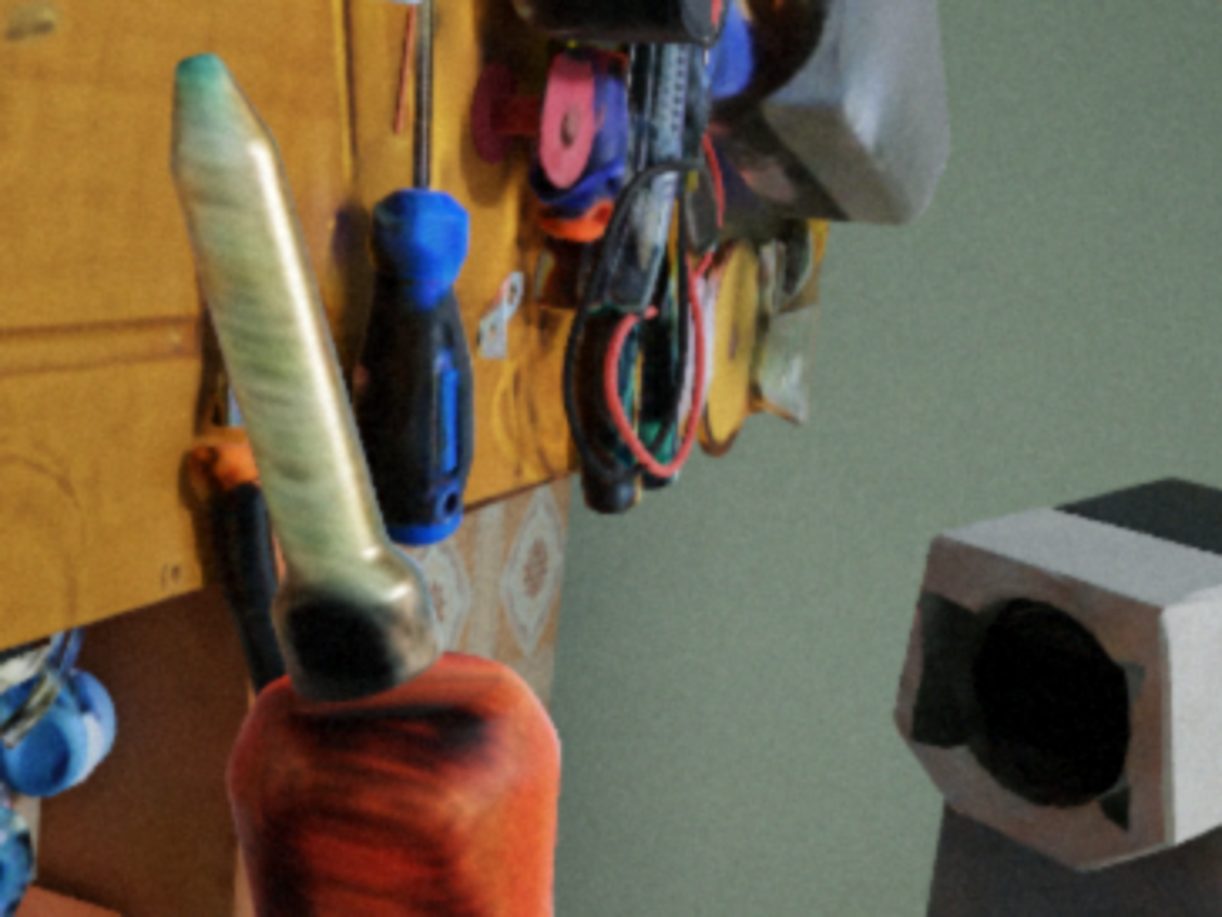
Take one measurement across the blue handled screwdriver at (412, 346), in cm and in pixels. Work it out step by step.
Physical span ≈ 14.2 cm
Edge pixels: (412, 36), (412, 546)
Span in the image = 546 - 36 = 510 px
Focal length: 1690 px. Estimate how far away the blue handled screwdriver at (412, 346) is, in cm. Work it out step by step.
Depth = focal length · physical span / span in the image = 1690 · 14.2 / 510 = 47.1 cm
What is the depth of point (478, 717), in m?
0.12
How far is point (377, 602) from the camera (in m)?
0.12
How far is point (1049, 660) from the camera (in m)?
0.20
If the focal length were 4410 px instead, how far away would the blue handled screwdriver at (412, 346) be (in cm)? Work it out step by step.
Depth = focal length · physical span / span in the image = 4410 · 14.2 / 510 = 122.8 cm
